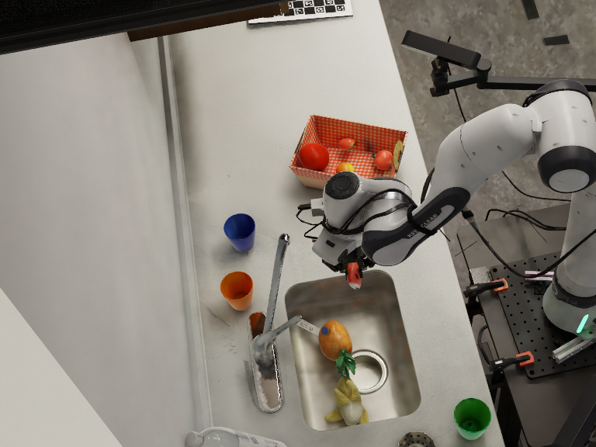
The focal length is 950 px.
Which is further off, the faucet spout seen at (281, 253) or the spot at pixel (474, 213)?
The spot at pixel (474, 213)
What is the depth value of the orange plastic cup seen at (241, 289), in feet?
7.6 ft
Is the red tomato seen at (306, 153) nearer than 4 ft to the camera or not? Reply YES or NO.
NO
